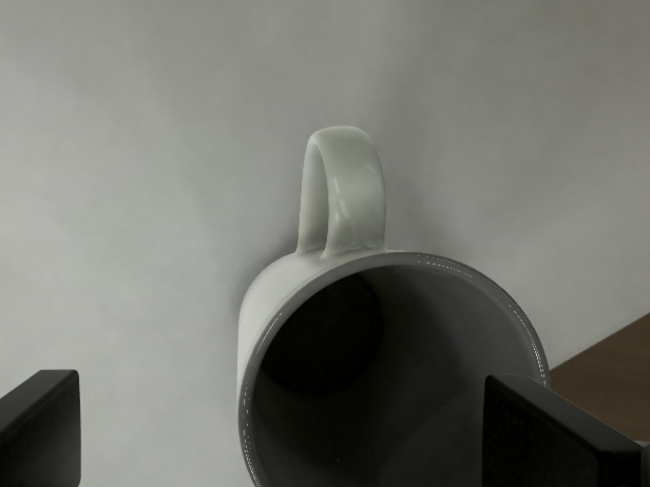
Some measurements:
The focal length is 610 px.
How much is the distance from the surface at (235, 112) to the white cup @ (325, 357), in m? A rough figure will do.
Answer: 0.12
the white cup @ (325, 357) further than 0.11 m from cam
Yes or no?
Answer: Yes
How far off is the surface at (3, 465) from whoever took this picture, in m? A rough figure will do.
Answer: 0.07
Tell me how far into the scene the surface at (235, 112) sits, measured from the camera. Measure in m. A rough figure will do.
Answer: 0.27
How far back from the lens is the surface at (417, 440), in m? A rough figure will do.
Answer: 0.21
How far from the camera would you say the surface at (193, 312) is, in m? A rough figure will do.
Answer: 0.27
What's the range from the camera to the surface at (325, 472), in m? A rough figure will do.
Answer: 0.20
